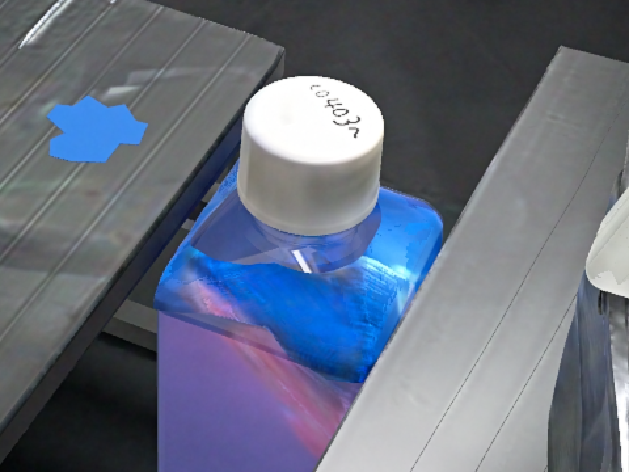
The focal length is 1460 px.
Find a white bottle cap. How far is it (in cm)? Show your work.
Pixel: (326, 125)
Endpoints: (302, 234), (319, 77)
Apparent span = sqrt((319 - 302)**2 + (234 - 77)**2) = 158 px
Real span ~ 4.5 cm
Depth = focal length * real span / apparent span = 1460 * 4.5 / 158 = 41.6 cm
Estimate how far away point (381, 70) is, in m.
0.724
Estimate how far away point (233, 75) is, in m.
0.462
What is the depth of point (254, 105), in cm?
40.2
